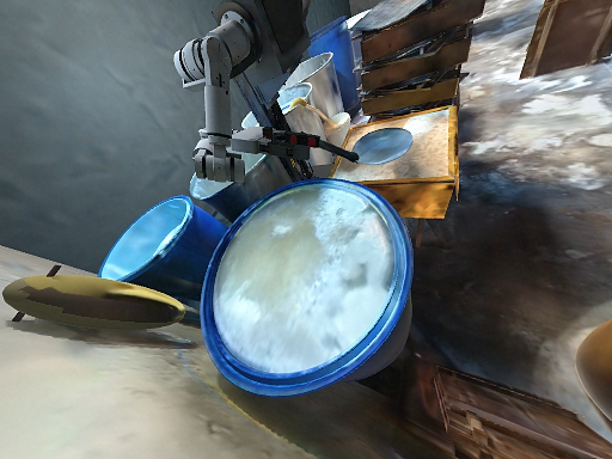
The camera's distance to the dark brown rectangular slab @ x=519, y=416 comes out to 579 millimetres.
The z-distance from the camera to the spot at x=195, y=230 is 948 millimetres.
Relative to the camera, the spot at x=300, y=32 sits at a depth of 772 millimetres.
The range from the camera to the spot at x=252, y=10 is 591 millimetres.
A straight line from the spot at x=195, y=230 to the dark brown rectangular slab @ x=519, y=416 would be 1457 millimetres long.
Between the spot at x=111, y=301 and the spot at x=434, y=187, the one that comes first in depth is the spot at x=111, y=301.
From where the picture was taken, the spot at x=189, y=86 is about 571 millimetres away.
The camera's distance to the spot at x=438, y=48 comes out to 920 millimetres.
